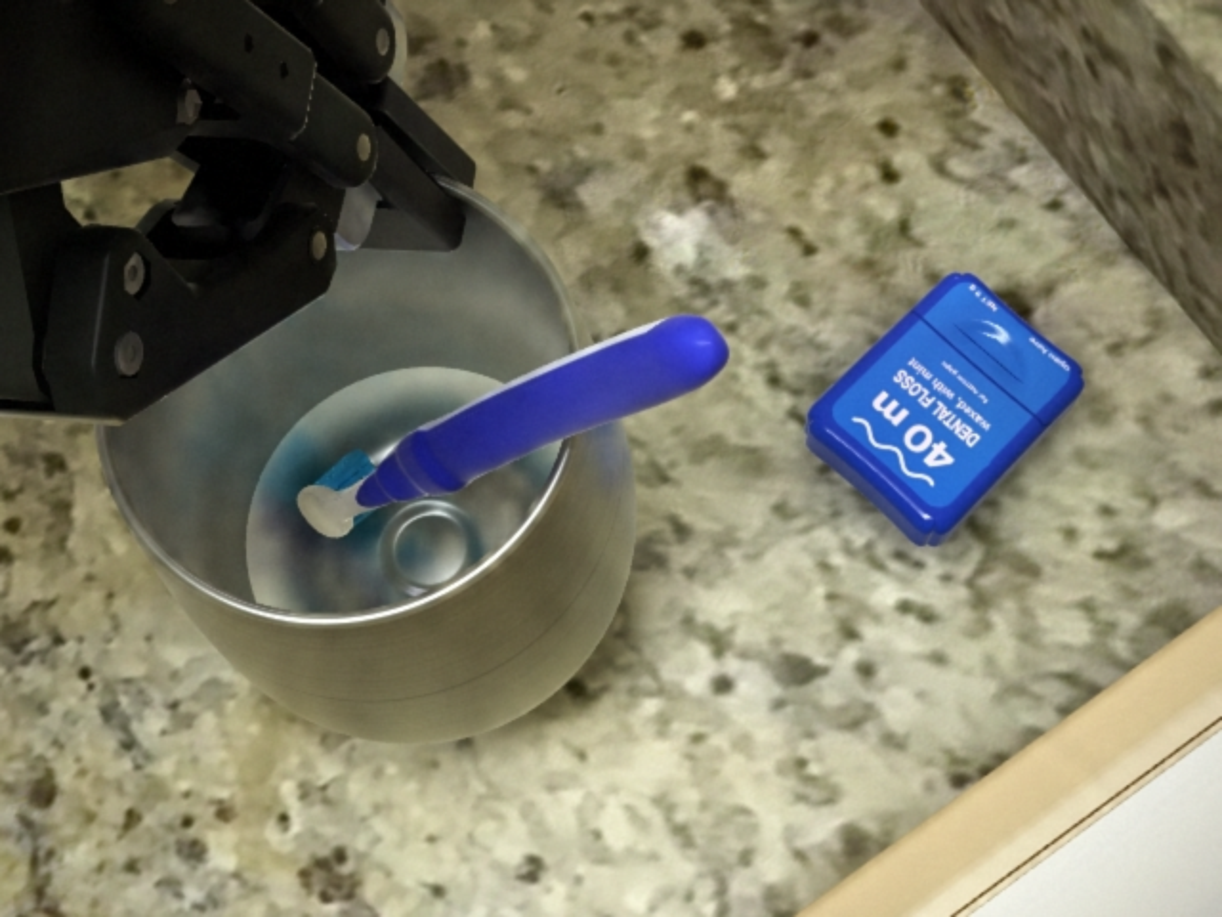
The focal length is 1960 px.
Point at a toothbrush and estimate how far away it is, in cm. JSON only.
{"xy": [354, 488], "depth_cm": 35.4}
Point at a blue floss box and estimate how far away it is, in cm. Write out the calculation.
Pixel: (959, 442)
Opposite edges: (860, 492), (1023, 321)
Size in pixels = √((1023 − 860)² + (492 − 321)²) = 236 px
Actual size ≈ 5.1 cm
Distance = focal length × actual size / size in pixels = 1960 × 5.1 / 236 = 42.4 cm
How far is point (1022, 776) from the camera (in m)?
0.27
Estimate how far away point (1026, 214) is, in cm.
45.0
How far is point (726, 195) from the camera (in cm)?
45.3
